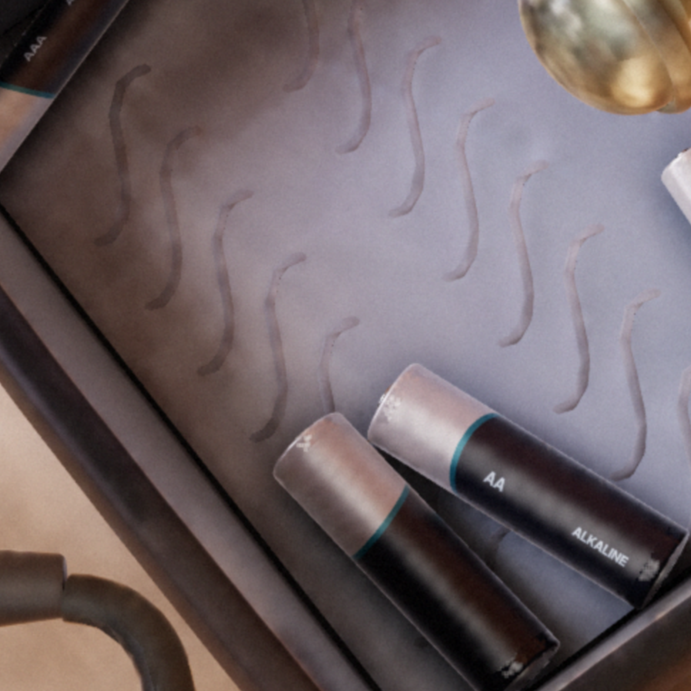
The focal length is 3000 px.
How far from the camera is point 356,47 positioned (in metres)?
0.487

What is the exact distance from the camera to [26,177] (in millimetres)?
484

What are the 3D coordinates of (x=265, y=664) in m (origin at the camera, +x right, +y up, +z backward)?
(-0.011, -0.043, -0.406)

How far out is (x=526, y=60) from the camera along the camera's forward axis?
0.485 metres

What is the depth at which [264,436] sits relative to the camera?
0.468 meters

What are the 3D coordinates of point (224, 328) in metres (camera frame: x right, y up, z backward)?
(-0.019, 0.003, -0.474)

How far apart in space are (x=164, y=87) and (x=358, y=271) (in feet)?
0.148

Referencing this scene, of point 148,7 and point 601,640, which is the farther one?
point 148,7

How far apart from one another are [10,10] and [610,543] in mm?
133

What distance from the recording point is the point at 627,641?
407 millimetres

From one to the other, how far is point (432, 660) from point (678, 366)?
0.060m

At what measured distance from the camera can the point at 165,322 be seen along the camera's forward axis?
0.475 m

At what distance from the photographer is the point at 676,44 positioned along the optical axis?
0.270 metres

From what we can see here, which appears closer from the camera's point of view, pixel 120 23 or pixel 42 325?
pixel 42 325

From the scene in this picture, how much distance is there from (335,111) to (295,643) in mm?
101

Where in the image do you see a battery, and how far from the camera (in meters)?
(479, 610), 0.442 meters

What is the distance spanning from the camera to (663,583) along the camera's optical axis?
18.00 inches
